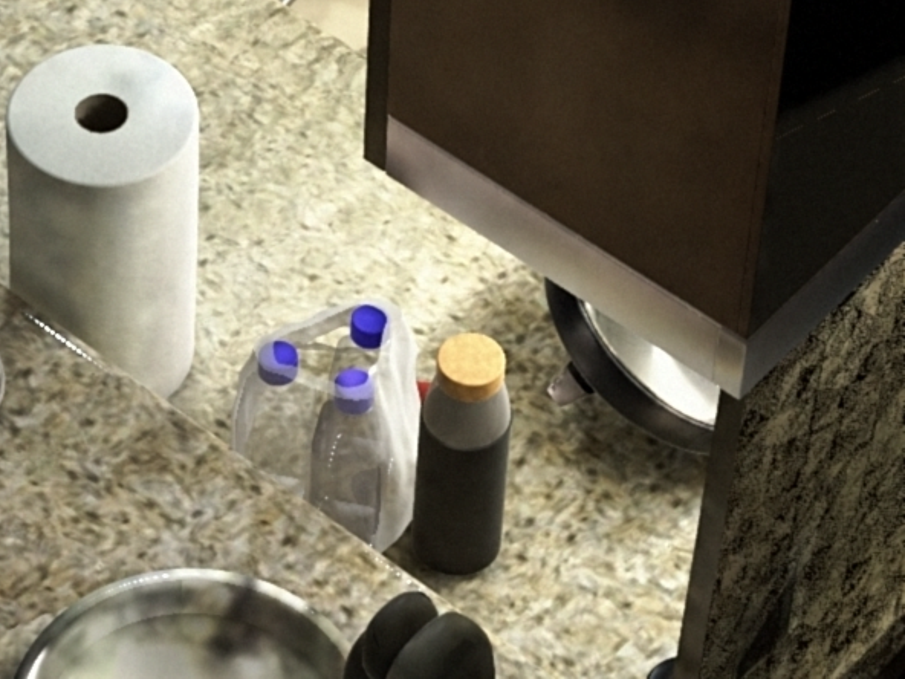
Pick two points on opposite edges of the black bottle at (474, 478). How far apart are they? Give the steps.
Physical size ~ 7.0 cm
Edges: (415, 473), (507, 481)
Apparent size = sqrt((507 - 415)**2 + (481 - 473)**2) = 92 px
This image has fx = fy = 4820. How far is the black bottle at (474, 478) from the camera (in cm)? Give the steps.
Distance from the camera = focal length * physical size / apparent size = 4820 * 7.0 / 92 = 366.7 cm
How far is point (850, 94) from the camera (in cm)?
301.0
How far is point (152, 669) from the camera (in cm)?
355.5
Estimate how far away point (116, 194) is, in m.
3.676
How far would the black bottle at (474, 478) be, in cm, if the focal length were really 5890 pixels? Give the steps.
Distance from the camera = focal length * physical size / apparent size = 5890 * 7.0 / 92 = 448.2 cm
